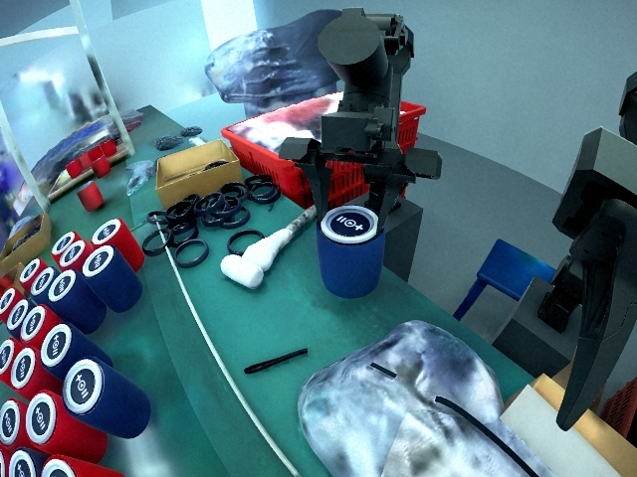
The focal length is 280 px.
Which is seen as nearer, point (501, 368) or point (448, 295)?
point (501, 368)

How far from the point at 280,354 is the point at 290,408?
0.084 metres

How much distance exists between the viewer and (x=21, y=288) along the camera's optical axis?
1.602 ft

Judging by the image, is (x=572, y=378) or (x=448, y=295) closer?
(x=572, y=378)

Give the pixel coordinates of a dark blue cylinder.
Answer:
(344, 275)

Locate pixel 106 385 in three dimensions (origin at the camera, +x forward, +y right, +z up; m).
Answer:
(0.211, -0.234, -0.162)

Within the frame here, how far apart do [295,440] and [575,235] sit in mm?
337

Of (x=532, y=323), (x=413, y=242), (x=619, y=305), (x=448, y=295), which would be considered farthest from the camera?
(x=448, y=295)

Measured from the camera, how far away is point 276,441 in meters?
0.269

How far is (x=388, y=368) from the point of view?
0.232 metres

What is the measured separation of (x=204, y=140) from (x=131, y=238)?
0.825 metres

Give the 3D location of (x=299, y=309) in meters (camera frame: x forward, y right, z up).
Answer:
(0.426, -0.031, -0.112)

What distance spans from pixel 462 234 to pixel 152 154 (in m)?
1.659

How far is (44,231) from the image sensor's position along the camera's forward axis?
0.663 m

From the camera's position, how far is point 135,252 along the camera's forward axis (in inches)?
18.56

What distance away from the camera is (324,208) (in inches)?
13.33

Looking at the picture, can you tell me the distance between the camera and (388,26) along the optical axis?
0.805 feet

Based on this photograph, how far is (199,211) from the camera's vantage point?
0.584 meters
